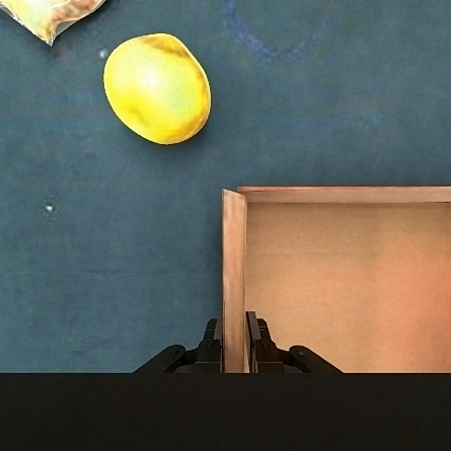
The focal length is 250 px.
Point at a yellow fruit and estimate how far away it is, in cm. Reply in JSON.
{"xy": [158, 78], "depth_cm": 15.8}
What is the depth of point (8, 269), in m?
0.245
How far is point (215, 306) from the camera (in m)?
0.251
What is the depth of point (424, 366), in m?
0.248
